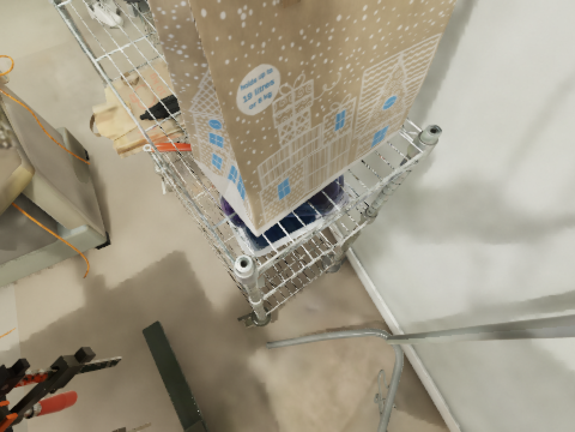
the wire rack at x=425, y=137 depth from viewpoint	51.5 cm
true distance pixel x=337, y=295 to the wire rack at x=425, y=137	101.5 cm
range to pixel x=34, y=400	34.8 cm
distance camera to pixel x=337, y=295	140.1 cm
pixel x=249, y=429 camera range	116.4 cm
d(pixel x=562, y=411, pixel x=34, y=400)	99.0 cm
